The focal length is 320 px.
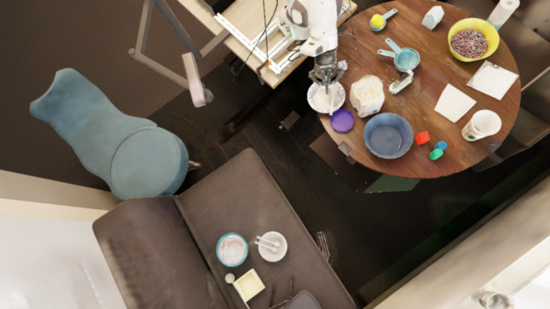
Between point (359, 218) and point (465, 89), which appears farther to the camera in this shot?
point (359, 218)

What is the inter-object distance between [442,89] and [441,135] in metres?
0.189

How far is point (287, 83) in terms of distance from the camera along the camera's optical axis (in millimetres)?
2355

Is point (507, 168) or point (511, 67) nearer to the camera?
point (511, 67)

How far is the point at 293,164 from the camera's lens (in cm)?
235.1

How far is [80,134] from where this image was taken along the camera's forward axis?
6.901 feet

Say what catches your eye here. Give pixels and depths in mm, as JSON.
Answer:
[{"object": "white paper", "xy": [448, 99], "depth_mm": 1212}, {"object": "large jar", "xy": [367, 94], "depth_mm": 1145}, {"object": "yellow bowl", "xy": [483, 27], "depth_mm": 1215}, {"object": "chair", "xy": [119, 140], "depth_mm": 2121}, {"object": "dark blue bowl", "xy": [397, 139], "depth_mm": 1202}]

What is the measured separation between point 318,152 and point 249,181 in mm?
518

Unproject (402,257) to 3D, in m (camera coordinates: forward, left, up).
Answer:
(2.081, -0.833, -0.675)

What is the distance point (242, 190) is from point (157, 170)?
557mm

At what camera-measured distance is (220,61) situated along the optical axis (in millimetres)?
2669

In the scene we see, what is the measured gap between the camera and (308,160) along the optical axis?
2341mm

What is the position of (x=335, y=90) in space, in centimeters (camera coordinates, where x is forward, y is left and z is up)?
(124.9, -23.7, 25.0)

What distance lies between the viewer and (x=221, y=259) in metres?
1.783

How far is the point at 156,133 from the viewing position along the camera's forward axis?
208.3cm

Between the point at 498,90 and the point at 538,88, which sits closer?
the point at 498,90

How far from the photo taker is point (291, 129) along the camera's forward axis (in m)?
2.421

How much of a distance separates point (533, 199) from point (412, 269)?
78.3cm
